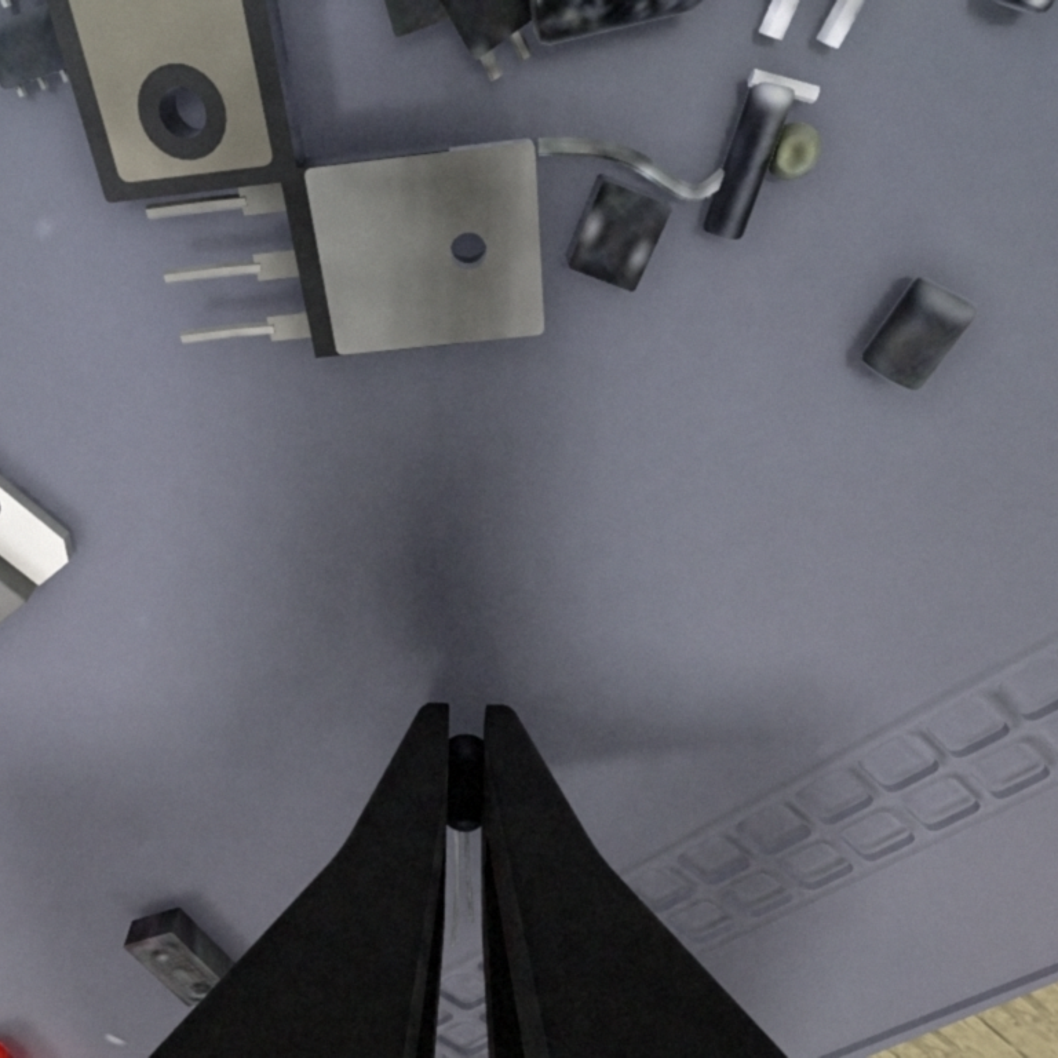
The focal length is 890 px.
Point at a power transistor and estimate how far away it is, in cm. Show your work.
Pixel: (353, 255)
Opposite edges: (164, 273), (538, 232)
Size in the image = √((538 − 164)² + (273 − 232)²) = 376 px
Actual size ≈ 3.2 cm
Distance from the camera = focal length × actual size / size in the image = 890 × 3.2 / 376 = 7.6 cm
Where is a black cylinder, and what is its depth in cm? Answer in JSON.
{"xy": [751, 163], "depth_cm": 7.0}
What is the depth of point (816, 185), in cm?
7.5
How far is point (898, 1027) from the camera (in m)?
0.14
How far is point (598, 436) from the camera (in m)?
0.09
